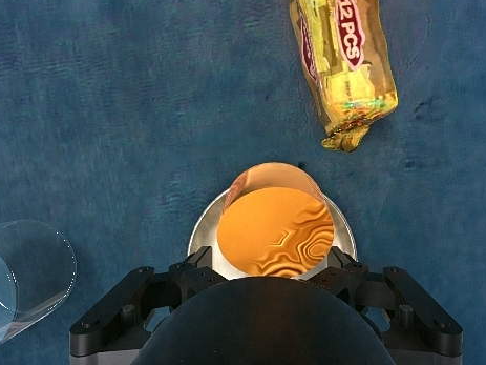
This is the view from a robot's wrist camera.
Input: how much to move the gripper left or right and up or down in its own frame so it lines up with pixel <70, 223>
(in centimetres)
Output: Left by 17 cm, up by 2 cm
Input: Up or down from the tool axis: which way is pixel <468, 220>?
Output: Up
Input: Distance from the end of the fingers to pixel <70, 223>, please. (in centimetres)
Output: Roughly 17 cm
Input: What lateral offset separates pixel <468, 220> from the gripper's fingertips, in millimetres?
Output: Right by 170 mm
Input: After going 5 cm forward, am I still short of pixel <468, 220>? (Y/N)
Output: N
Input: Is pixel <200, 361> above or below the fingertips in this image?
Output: Below
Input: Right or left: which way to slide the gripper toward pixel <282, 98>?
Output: Right
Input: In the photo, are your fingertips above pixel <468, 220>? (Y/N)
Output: N
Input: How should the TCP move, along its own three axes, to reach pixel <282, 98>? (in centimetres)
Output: Right by 1 cm, up by 13 cm, forward by 2 cm
